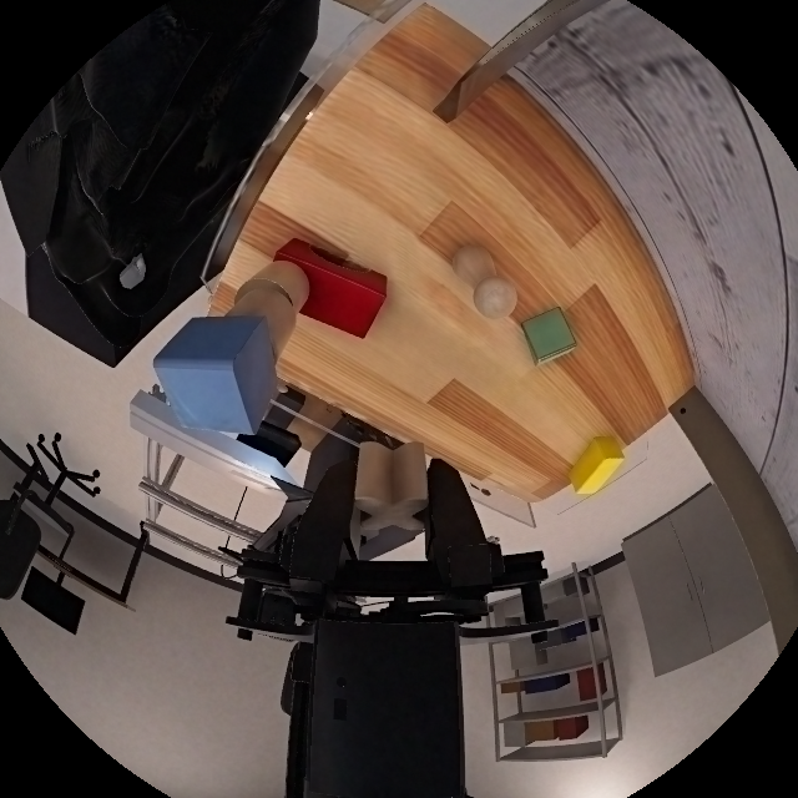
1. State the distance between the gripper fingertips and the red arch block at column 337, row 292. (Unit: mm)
roughly 93 mm
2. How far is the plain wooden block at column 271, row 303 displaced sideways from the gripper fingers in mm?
left 47 mm
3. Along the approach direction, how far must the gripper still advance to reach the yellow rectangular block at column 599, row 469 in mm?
roughly 78 mm
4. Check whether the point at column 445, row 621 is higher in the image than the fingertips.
no
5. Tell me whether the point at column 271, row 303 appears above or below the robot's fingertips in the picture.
above
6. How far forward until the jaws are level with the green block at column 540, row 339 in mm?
roughly 97 mm
